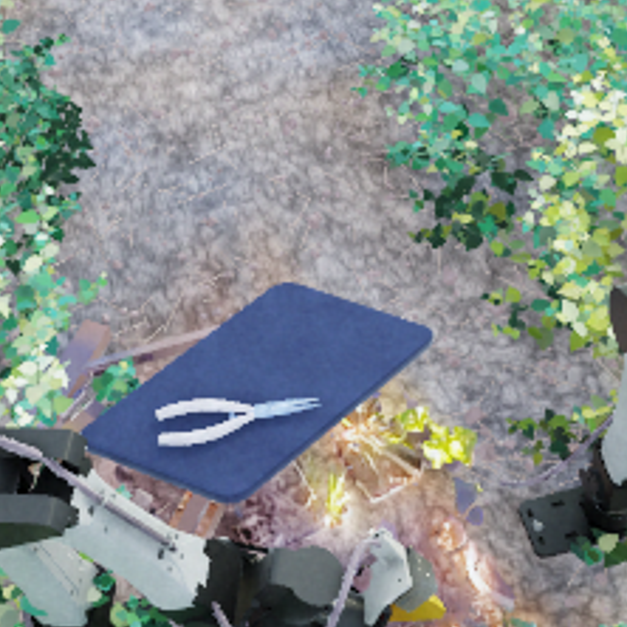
What's farther from the viewpoint: the low stool located at x=241, y=368 or the surface at x=66, y=540? the low stool located at x=241, y=368
distance camera the surface at x=230, y=456 around 1.29 metres
In this photo, does the surface at x=272, y=399 lie less than 2.1 metres from the point the shot was taken from? yes
need distance the surface at x=230, y=456 to the low stool located at x=241, y=368 around 0.10 metres
From the camera's viewpoint, is the surface at x=326, y=303 closer in than the surface at x=266, y=574? no
